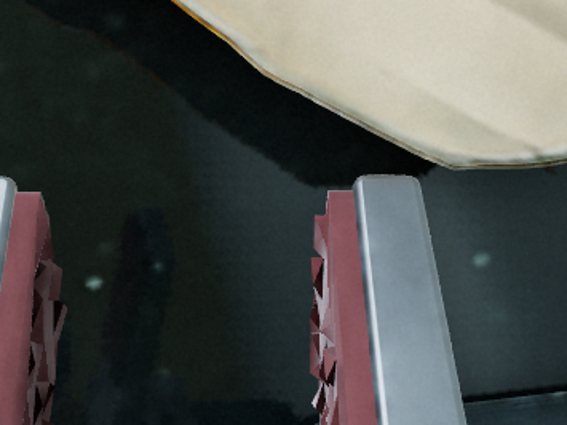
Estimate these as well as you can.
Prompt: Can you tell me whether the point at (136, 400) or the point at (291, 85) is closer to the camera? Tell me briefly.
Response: The point at (291, 85), by the look of it.

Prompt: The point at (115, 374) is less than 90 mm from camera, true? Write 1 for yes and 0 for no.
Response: 0

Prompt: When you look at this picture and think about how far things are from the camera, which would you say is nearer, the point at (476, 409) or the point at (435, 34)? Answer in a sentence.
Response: That would be the point at (435, 34).

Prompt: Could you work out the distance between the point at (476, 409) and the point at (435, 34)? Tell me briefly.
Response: Close to 63 mm.

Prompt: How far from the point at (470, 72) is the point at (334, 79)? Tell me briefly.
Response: approx 17 mm

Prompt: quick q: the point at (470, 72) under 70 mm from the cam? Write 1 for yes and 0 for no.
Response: 0

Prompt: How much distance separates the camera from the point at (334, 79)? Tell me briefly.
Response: 164 mm, roughly.

